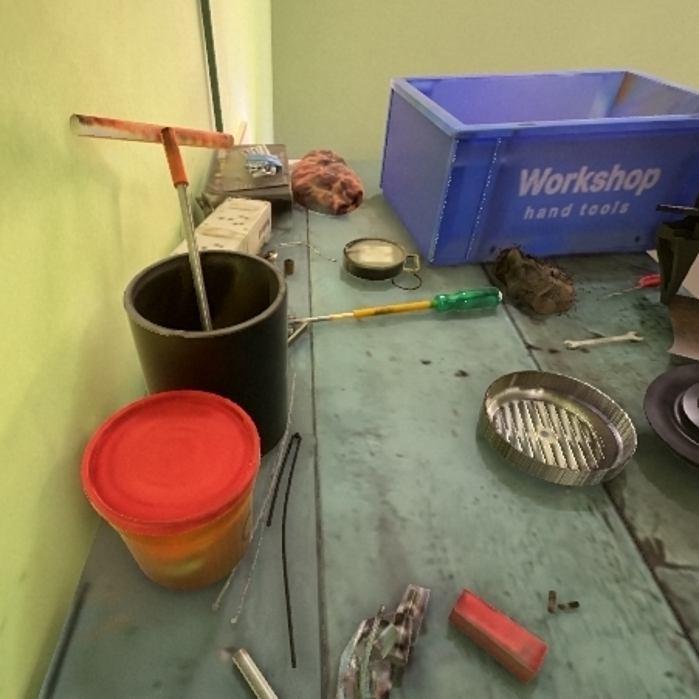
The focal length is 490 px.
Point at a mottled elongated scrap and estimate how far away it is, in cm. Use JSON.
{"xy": [355, 681], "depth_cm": 27.7}
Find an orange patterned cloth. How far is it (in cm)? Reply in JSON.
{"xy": [309, 180], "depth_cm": 79.6}
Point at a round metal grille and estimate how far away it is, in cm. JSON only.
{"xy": [614, 430], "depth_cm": 41.5}
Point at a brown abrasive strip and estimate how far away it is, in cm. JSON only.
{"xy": [696, 324], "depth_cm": 52.6}
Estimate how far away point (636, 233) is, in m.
0.64
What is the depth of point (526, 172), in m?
0.57
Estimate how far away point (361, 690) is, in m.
0.27
